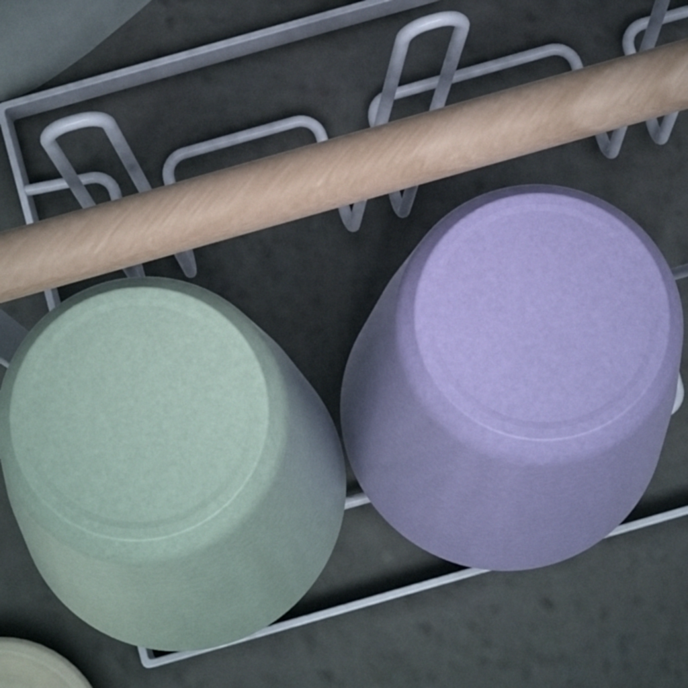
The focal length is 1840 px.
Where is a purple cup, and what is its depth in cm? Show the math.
Location: (514, 463)
Endpoints: (375, 305), (661, 449)
Apparent span = sqrt((661 - 375)^2 + (449 - 305)^2) = 320 px
Physical span: about 7.2 cm
Distance from the camera = focal length * physical span / apparent span = 1840 * 7.2 / 320 = 41.4 cm
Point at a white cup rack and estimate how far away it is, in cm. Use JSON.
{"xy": [381, 146], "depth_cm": 36.1}
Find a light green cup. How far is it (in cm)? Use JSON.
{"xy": [120, 420], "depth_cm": 37.3}
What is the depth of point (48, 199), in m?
0.532
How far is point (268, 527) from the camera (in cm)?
39.2
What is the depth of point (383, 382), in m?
0.404
